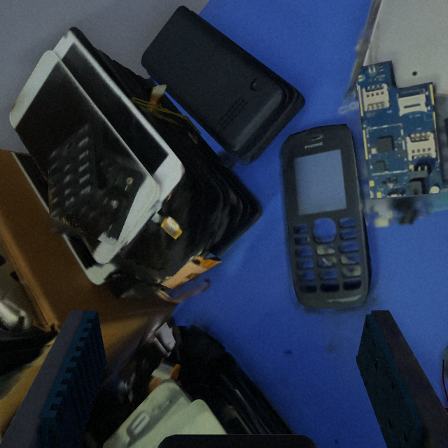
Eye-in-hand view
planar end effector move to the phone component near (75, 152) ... left 8.2 cm, up 2.9 cm
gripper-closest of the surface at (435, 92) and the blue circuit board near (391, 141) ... the blue circuit board near (391, 141)
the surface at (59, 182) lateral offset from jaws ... left 9.2 cm
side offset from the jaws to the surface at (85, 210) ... left 7.5 cm
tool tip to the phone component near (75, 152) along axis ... 11.0 cm
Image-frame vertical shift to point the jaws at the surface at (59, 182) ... up
